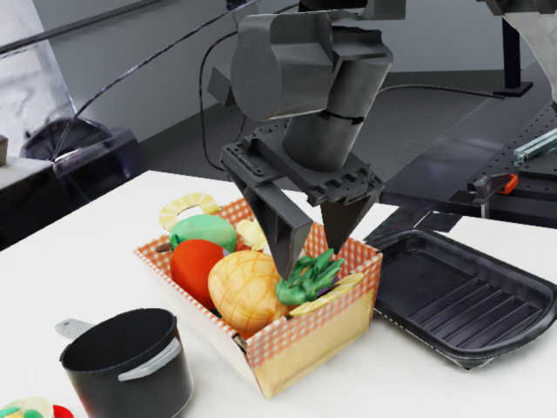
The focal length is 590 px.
### The basket @ [323, 324] is less than 40 centimeters from camera, true? True or false?
false

### Estimate, in the real 3D scene, the distance from the black pot without lid @ [128, 363] to the basket @ [323, 324]. Answer in centimetres.
19 centimeters

### camera to the black roasting tray @ [423, 298] distance pls
Answer in centimetres.
67 centimeters

### Give me the depth of the surface at [545, 90]. Answer in centimetres.
121 centimeters

### Does the black pot without lid @ [128, 363] fall at a range of less than 40 centimeters from the camera? True or false?
false

### Could you estimate how far the surface at [124, 219] is from the camera in centimetres?
106 centimeters

### how far away is the surface at [527, 306] from the camera in this shot
Answer in centimetres.
62 centimeters

